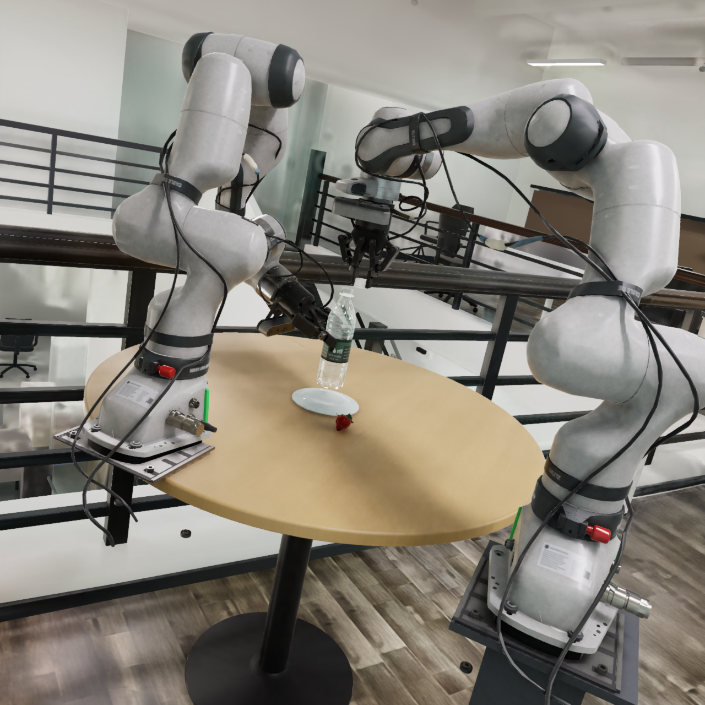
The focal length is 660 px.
(1) Give me the depth of the white plate @ column 328, row 402. Answer in a sentence.
Solution: The white plate @ column 328, row 402 has a depth from the camera of 1.48 metres.
(2) Please determine how far apart the white plate @ column 328, row 402 and the spot at column 513, row 672 are. Answer in a sentence.
Solution: The 3D distance between the white plate @ column 328, row 402 and the spot at column 513, row 672 comes to 0.73 metres.
(3) How far does the spot at column 122, row 473 sit from the spot at column 146, row 410? Answer in a sentence.
Solution: The actual distance between the spot at column 146, row 410 and the spot at column 122, row 473 is close to 0.89 metres.
(4) Hey, which is nearer the camera, the spot at column 122, row 473 or the clear water bottle @ column 346, row 320? Answer in a sentence.
Solution: Between the spot at column 122, row 473 and the clear water bottle @ column 346, row 320, the lens is nearest to the clear water bottle @ column 346, row 320.
(5) depth from camera for the spot at column 519, row 446
Answer in a sentence.
Solution: The distance from the camera to the spot at column 519, row 446 is 1.48 metres.
(6) What's the z-distance of the spot at column 375, row 415 from the camera? Answer in a sentence.
Solution: The spot at column 375, row 415 sits 1.49 metres from the camera.
(7) how far away is the spot at column 146, row 410 from the camera in this shot
Answer in a sentence.
Solution: The depth of the spot at column 146, row 410 is 1.06 metres.
(8) Is the spot at column 210, row 300 set back farther from the camera than the spot at column 513, row 672?
Solution: yes
